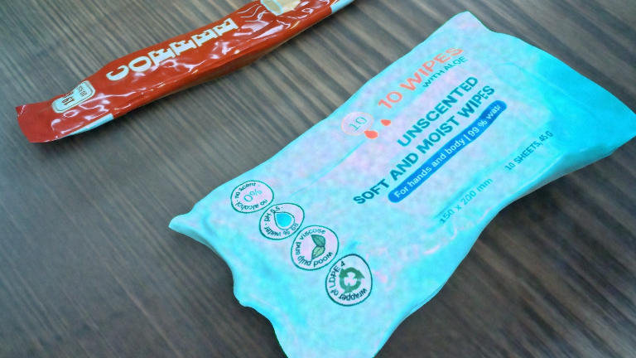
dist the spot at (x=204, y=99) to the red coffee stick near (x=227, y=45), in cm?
2.2 cm.
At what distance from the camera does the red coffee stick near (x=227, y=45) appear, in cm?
32.2 cm.
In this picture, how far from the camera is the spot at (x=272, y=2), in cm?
33.7 cm.
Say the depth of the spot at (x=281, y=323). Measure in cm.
24.7 cm.
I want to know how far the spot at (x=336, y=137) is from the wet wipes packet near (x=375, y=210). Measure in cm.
3.4 cm.
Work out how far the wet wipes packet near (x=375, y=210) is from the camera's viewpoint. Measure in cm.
25.9 cm.
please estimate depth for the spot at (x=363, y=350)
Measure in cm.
23.5 cm.
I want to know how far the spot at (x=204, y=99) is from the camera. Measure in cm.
33.2 cm.
